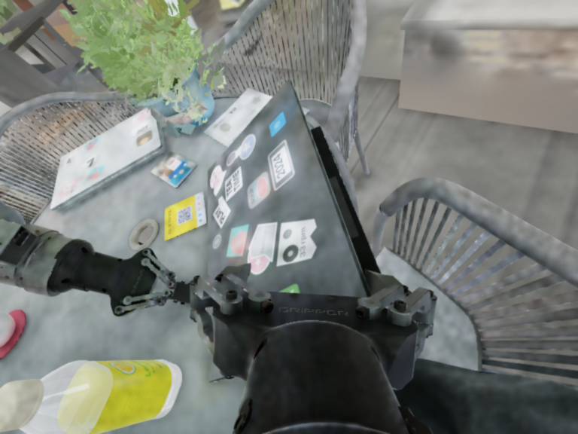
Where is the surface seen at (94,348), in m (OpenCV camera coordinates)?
(-0.317, 0.214, 0.401)

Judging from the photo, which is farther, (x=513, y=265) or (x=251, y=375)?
(x=513, y=265)

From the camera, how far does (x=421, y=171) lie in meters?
1.199

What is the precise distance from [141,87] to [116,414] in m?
0.511

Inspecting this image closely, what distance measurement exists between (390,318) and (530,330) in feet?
1.516

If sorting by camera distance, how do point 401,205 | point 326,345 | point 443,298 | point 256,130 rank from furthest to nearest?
point 443,298 > point 401,205 > point 256,130 > point 326,345

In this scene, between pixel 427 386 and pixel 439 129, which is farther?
pixel 439 129

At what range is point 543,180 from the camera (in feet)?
3.331

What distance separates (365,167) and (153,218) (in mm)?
997

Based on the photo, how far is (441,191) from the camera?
1.230ft

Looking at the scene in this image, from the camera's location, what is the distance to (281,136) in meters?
0.342

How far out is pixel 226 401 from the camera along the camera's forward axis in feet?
1.008

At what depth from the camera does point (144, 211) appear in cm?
52.8

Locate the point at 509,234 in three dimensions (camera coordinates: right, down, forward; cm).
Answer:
(28.4, 2.3, 31.7)

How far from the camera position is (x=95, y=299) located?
0.451 meters

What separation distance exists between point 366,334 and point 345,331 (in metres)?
0.023

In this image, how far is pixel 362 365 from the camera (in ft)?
0.226
